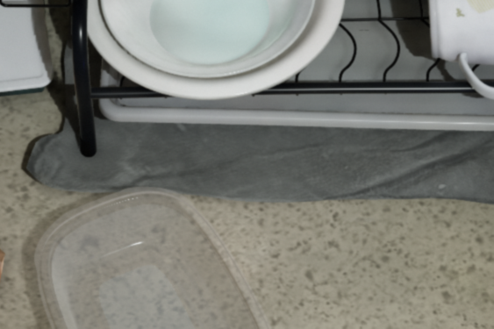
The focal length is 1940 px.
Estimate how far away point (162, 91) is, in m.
1.61
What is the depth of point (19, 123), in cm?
172.4
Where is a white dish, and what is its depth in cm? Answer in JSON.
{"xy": [166, 8], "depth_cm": 169.5}
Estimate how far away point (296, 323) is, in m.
1.60
